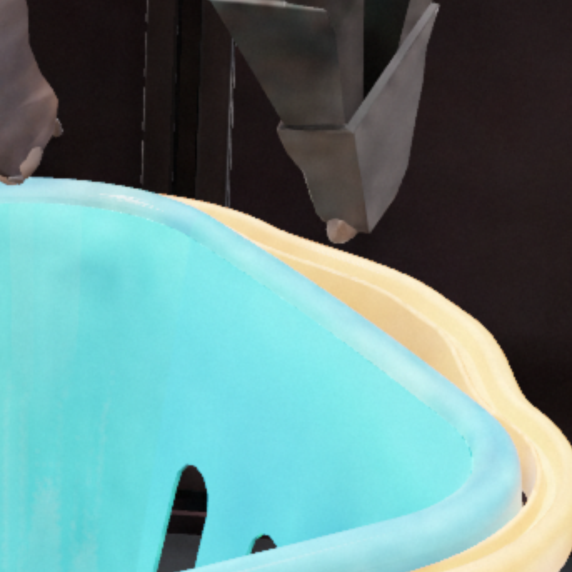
Work out how far pixel (35, 532) is from the camera's viewpoint.
a. 46.3 cm b. 234.9 cm c. 79.6 cm d. 136.7 cm
-> c
How far is pixel (467, 441) away from pixel (132, 294)?
a. 23.1 cm b. 11.7 cm
-> b
Between pixel (557, 512) and pixel (260, 232), what's closest to the camera?
a. pixel (260, 232) b. pixel (557, 512)
-> b
Estimate how far from the lens pixel (539, 297) is.
a. 92.3 cm b. 55.8 cm
-> a
